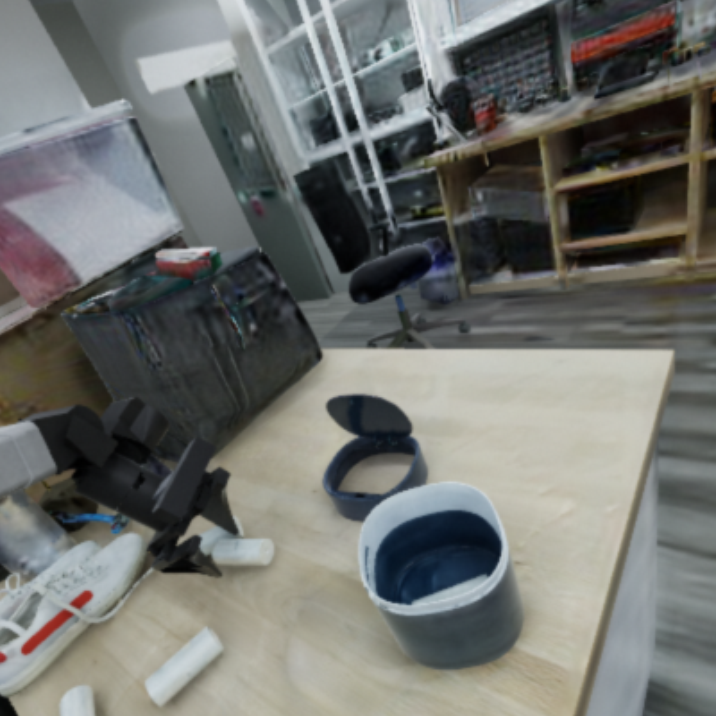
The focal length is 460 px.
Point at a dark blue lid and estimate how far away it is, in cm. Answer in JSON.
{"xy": [369, 414], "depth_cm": 61.9}
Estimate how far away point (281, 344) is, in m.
0.946
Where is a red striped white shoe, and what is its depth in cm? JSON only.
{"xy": [38, 620], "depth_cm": 59.8}
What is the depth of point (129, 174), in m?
1.088
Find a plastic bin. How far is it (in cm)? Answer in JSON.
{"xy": [58, 183], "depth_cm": 98.1}
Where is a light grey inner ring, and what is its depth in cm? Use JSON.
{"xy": [369, 534], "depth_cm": 46.4}
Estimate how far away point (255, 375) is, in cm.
88.9
